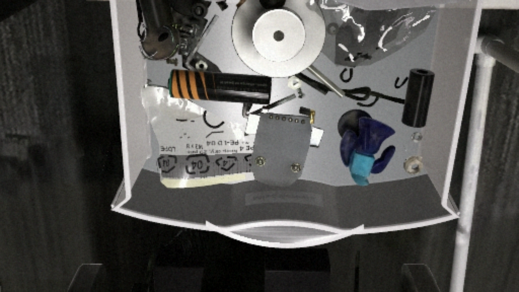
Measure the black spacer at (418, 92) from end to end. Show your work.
Real span: about 2.9 cm
Opposite edges: (412, 126), (423, 69)
Span in the image = sqrt((423 - 412)^2 + (126 - 69)^2) = 58 px
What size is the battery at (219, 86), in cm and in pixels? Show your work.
Real span: about 5.0 cm
Opposite edges: (168, 83), (271, 90)
Span in the image = sqrt((271 - 168)^2 + (90 - 83)^2) = 103 px
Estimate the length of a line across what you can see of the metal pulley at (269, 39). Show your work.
Real span: about 4.3 cm
Opposite edges: (232, 39), (325, 39)
Span in the image = 325 - 232 = 93 px
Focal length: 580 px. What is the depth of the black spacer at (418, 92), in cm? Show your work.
Depth = focal length * real span / span in the image = 580 * 2.9 / 58 = 29.0 cm
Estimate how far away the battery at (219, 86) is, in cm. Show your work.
Depth = focal length * real span / span in the image = 580 * 5.0 / 103 = 28.2 cm
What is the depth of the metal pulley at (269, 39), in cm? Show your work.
Depth = focal length * real span / span in the image = 580 * 4.3 / 93 = 26.8 cm
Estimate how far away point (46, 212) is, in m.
1.437
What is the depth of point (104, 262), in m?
1.496
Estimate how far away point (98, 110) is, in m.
1.324
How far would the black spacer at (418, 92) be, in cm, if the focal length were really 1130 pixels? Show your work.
Depth = focal length * real span / span in the image = 1130 * 2.9 / 58 = 56.5 cm
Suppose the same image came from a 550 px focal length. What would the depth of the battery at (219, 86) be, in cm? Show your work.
Depth = focal length * real span / span in the image = 550 * 5.0 / 103 = 26.7 cm
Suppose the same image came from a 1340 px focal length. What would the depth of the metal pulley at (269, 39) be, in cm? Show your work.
Depth = focal length * real span / span in the image = 1340 * 4.3 / 93 = 62.0 cm
